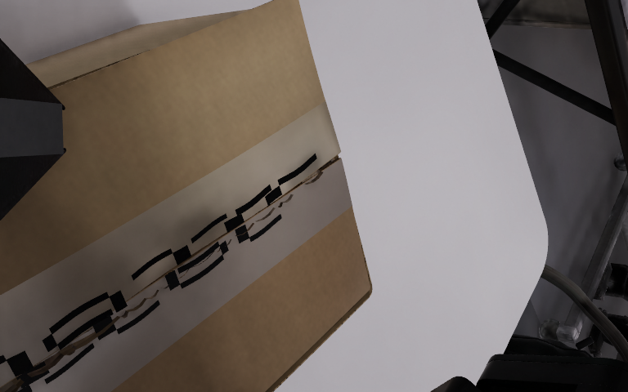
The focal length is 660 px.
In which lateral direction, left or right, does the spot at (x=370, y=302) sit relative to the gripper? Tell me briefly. Right, judging by the image.
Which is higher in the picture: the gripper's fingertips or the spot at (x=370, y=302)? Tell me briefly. In the picture, the gripper's fingertips appear higher than the spot at (x=370, y=302).
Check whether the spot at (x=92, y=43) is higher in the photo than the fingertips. Yes.
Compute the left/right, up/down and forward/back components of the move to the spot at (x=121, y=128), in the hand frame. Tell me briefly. Roughly 0.8 centimetres to the right, 0.1 centimetres up and 5.0 centimetres forward.
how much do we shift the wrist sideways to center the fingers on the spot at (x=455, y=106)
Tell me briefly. 14.8 centimetres to the right, approximately.
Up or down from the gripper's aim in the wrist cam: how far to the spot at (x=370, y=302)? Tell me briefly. Approximately 12.4 centimetres down.
